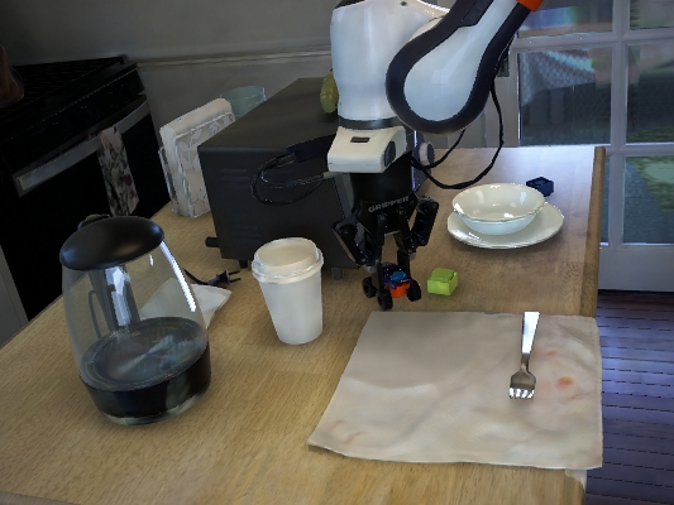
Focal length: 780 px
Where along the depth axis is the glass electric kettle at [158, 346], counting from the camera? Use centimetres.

84.1 centimeters

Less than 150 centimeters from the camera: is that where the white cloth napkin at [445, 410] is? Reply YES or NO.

YES

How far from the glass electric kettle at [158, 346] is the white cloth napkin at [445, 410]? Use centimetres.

31.7 centimeters

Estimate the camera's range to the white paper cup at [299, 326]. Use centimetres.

97.3 centimeters

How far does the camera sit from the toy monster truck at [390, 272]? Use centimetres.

97.1 centimeters

